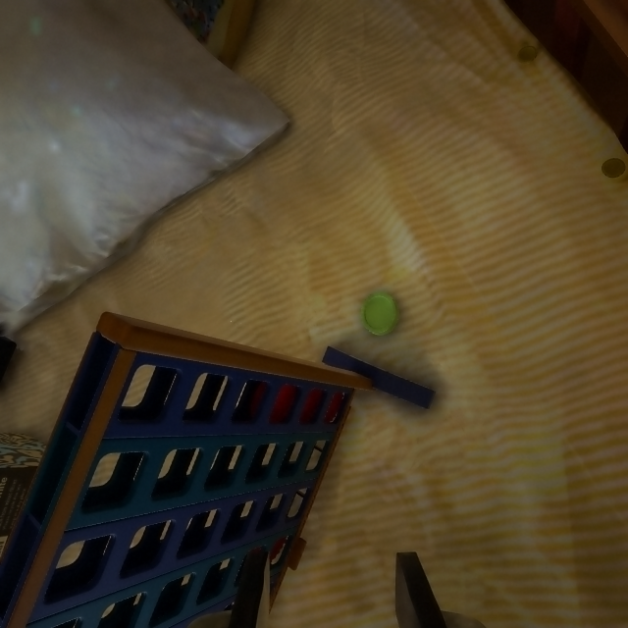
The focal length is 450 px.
<question>Can you tell me which is farther away, the blue gameboard at (55, 601) or pixel (31, 453)?</question>
<answer>Pixel (31, 453)</answer>
<question>Can you tell me which is farther away, pixel (460, 128) or pixel (606, 71)?</question>
<answer>Pixel (606, 71)</answer>
<question>Can you tell me which is farther away, the green disc at (373, 313) or pixel (226, 497)?</question>
<answer>The green disc at (373, 313)</answer>
<question>What's the length of the vector from the blue gameboard at (55, 601) to the green disc at (373, 313)?</question>
<answer>10.4 inches</answer>
<question>Depth of pixel (360, 412) from the viewer?</question>
<answer>14.2 inches</answer>
<question>From this vantage point, how far off is pixel (352, 125)?</question>
<answer>15.4 inches</answer>
<question>Depth estimate for pixel (520, 37), please.</question>
<answer>14.0 inches</answer>
